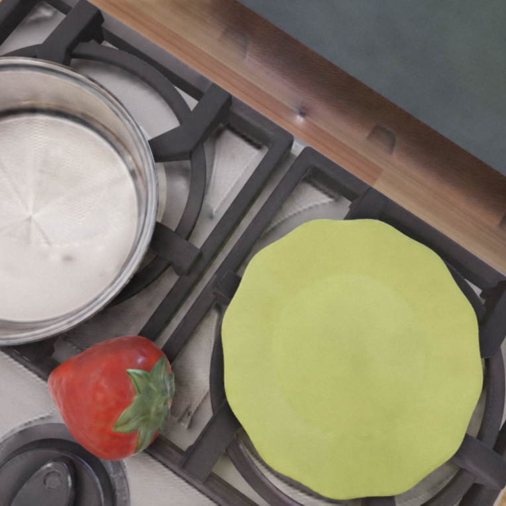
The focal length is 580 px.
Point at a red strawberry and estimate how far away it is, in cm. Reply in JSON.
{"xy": [101, 406], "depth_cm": 18.0}
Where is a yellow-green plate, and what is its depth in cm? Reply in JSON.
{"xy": [395, 347], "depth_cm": 21.5}
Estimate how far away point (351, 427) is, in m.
0.209
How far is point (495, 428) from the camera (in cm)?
22.0
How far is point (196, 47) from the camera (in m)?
0.270
